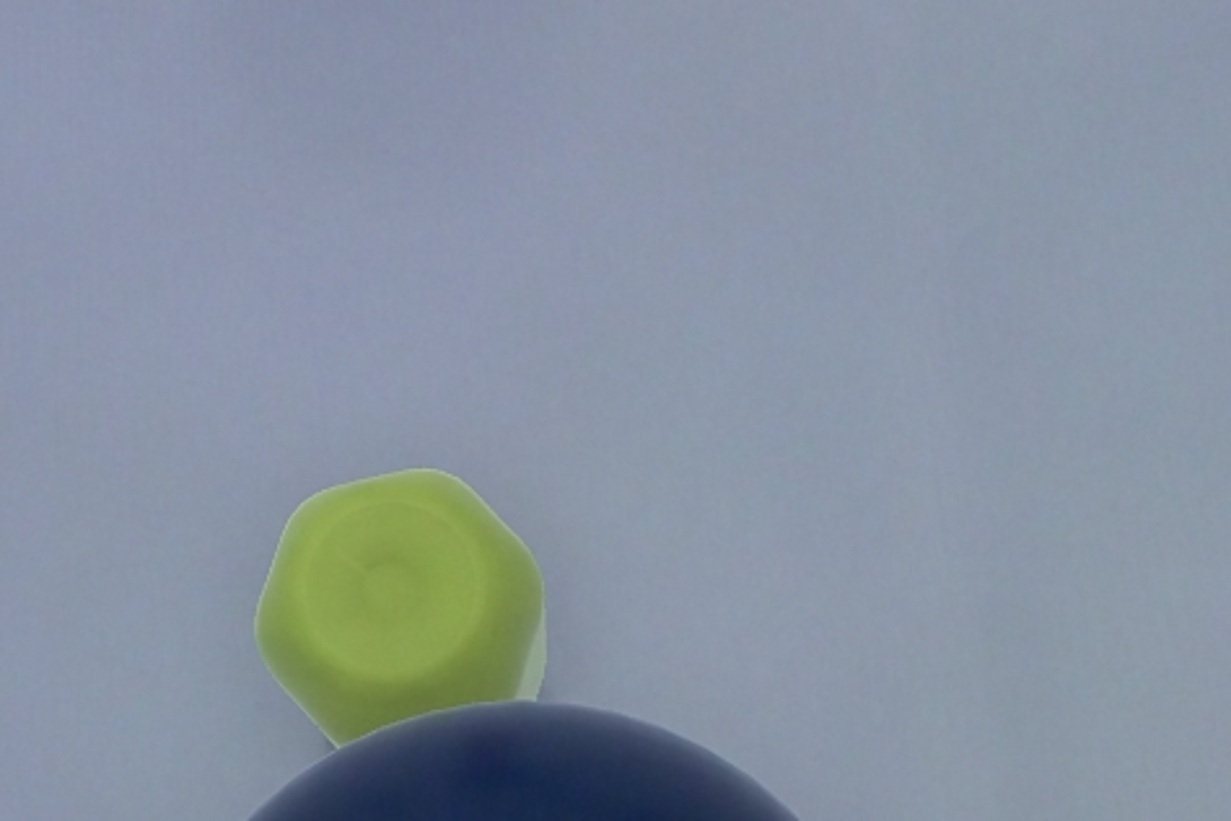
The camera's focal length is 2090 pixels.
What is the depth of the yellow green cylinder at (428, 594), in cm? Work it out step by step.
Real span ~ 2.0 cm
Edge pixels: (254, 636), (539, 568)
Span in pixels = sqrt((539 - 254)**2 + (636 - 568)**2) = 293 px
Depth = focal length * real span / span in pixels = 2090 * 2.0 / 293 = 14.3 cm
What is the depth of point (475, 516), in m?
0.14
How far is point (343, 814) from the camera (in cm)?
8.6
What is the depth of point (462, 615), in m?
0.14
